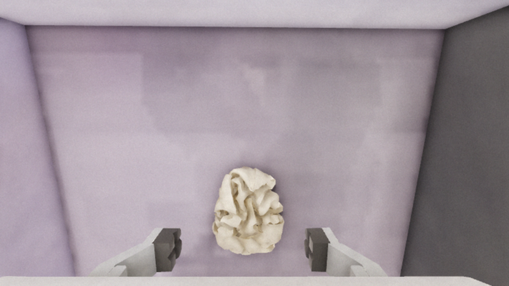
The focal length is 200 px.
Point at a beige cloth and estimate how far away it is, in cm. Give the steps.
Location: (232, 208)
Edges: (241, 254), (258, 169)
Apparent size = √((258 − 241)² + (254 − 169)²) = 87 px
Physical size ≈ 8.3 cm
Distance from the camera = focal length × physical size / apparent size = 200 × 8.3 / 87 = 19.1 cm
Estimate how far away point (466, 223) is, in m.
0.16
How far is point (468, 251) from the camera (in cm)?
15.5
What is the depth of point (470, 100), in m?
0.15
